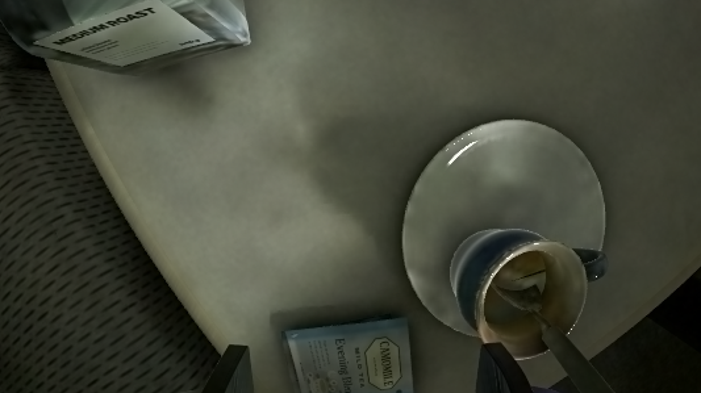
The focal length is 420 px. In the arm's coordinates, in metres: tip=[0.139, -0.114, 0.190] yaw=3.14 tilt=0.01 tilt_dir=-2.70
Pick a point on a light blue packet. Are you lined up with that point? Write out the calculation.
Light blue packet: at (378, 356)
Spot straight below the gripper: (360, 261)
Gap right in the image: about 0.011 m
Gap up in the image: about -0.061 m
Image right, in the arm's axes = (cos(yaw), sin(yaw)) = (cos(3.14), sin(3.14)) = (-1.000, 0.002)
Image up, in the arm's axes = (-sin(yaw), cos(yaw)) = (-0.002, -1.000)
Move = gap right * image right + gap up * image up = 0.011 * (-1.000, 0.002) + (-0.061) * (-0.002, -1.000) = (-0.011, 0.061) m
Goal = tip + move = (0.139, -0.114) + (-0.011, 0.061) = (0.128, -0.053) m
Length of the move = sqrt((-0.011)^2 + 0.061^2) = 0.062 m
Lined up (within 0.02 m)? 0.062 >= 0.02, so no
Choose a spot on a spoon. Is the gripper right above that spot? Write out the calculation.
Spoon: at (556, 343)
Spot straight below the gripper: (360, 261)
Gap right in the image: about 0.094 m
Gap up in the image: about -0.019 m
Image right, in the arm's axes = (cos(yaw), sin(yaw)) = (cos(3.14), sin(3.14)) = (-1.000, 0.002)
Image up, in the arm's axes = (-sin(yaw), cos(yaw)) = (-0.002, -1.000)
Move = gap right * image right + gap up * image up = 0.094 * (-1.000, 0.002) + (-0.019) * (-0.002, -1.000) = (-0.094, 0.019) m
Goal = tip + move = (0.139, -0.114) + (-0.094, 0.019) = (0.045, -0.095) m
Length of the move = sqrt((-0.094)^2 + 0.019^2) = 0.096 m
Lined up (within 0.02 m)? 0.096 >= 0.02, so no
